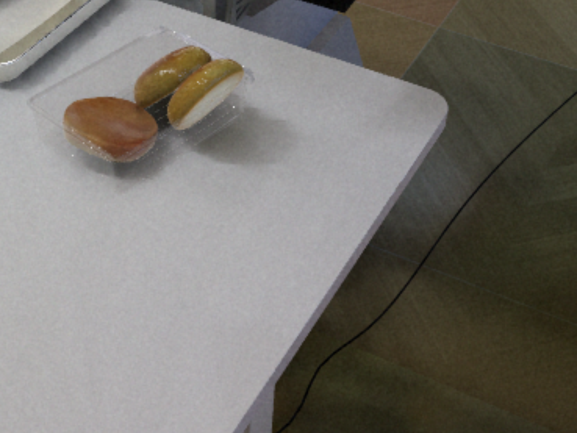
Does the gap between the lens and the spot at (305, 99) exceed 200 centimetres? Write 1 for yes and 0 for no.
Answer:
0
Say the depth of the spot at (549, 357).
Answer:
197 centimetres.
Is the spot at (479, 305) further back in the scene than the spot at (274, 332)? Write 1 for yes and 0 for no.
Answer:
1
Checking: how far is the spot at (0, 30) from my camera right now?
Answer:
118 centimetres.
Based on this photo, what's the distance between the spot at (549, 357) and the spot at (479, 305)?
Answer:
17 centimetres.
